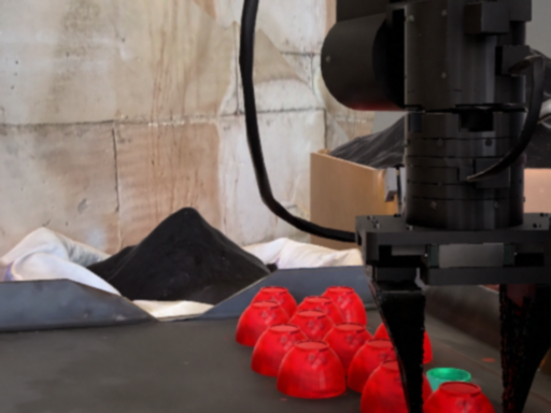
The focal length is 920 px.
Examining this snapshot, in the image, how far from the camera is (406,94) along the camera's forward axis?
0.442m

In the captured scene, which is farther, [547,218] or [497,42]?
[547,218]

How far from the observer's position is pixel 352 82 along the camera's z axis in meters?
0.492

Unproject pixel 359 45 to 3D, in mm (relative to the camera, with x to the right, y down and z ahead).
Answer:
(44, -84, 478)

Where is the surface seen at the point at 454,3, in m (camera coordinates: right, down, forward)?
(0.081, -0.091, 0.412)

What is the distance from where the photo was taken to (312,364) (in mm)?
528

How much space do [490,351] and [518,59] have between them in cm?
27.5

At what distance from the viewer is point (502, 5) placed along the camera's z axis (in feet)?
1.309

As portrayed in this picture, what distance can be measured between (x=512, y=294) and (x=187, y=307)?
0.407m

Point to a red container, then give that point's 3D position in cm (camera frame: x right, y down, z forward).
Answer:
[301,362], at (1.5, 9.1, 53.0)

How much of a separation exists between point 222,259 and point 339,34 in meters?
0.407

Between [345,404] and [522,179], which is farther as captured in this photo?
[345,404]

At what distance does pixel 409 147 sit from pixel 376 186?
0.499 m

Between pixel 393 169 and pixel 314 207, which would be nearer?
pixel 393 169

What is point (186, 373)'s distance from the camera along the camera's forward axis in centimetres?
57.0

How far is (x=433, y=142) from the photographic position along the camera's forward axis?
0.425 metres

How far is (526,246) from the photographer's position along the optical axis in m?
0.423

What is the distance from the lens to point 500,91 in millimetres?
417
